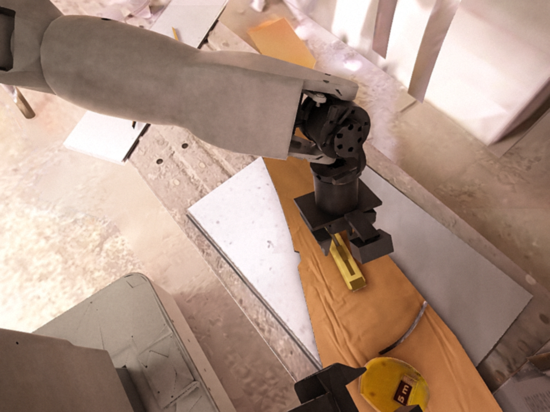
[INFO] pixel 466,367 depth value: 461mm
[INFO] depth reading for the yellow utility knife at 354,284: 502mm
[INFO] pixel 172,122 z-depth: 368mm
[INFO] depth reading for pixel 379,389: 419mm
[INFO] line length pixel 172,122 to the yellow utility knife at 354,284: 346mm
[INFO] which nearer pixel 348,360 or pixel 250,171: pixel 348,360
